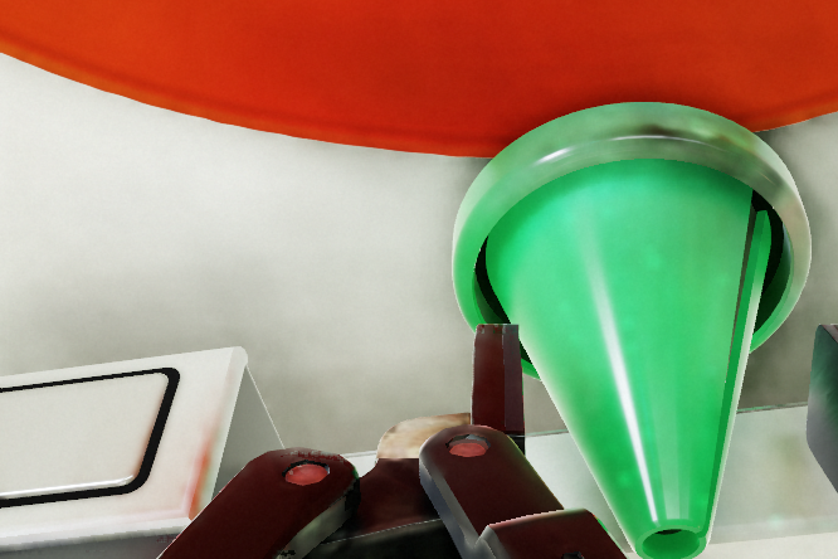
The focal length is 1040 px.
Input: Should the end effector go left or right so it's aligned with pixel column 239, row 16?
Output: left
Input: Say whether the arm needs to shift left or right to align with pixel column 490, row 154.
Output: left
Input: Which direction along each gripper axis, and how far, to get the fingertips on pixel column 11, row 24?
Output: left: 0.11 m, up: 0.05 m, forward: 0.03 m
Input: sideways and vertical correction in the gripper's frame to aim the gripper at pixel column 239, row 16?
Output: left: 0.07 m, up: 0.06 m
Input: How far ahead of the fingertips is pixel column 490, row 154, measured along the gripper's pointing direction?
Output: 0.04 m
